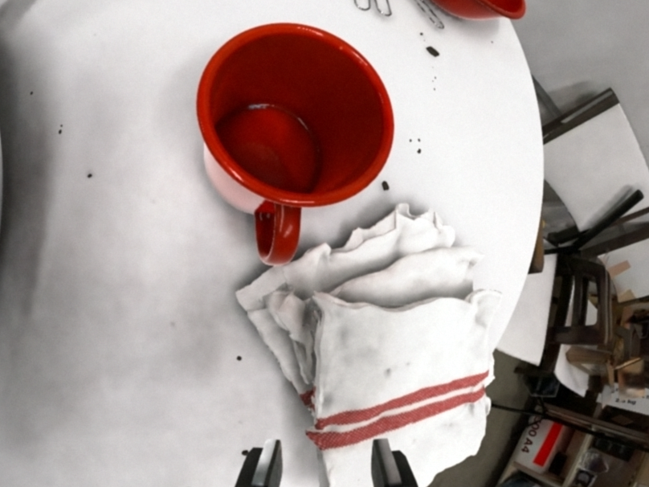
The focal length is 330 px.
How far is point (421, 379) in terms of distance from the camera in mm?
204

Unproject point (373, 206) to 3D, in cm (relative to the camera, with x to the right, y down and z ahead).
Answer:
(3.6, -2.7, 23.7)

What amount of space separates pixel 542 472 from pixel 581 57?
175.6 centimetres

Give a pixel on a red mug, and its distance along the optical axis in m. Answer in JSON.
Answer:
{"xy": [311, 141], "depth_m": 0.218}

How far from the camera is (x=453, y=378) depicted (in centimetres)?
21.5

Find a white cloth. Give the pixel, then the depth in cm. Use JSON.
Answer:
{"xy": [387, 366], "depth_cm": 19.0}

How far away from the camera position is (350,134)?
180mm

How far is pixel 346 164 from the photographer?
0.178 metres

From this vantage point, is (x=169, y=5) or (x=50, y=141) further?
(x=169, y=5)

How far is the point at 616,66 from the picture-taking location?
439 mm

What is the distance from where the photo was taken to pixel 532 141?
1.080 feet

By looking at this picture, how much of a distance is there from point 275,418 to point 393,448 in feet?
0.277

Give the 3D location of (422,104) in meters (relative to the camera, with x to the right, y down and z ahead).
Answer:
(0.084, -0.122, 0.261)

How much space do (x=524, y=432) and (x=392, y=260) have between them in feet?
5.775

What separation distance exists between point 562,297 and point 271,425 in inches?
45.43

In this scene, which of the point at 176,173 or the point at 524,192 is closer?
the point at 176,173

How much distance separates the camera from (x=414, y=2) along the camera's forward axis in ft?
0.884

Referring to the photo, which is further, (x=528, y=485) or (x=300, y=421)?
(x=528, y=485)

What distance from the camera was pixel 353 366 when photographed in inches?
7.09
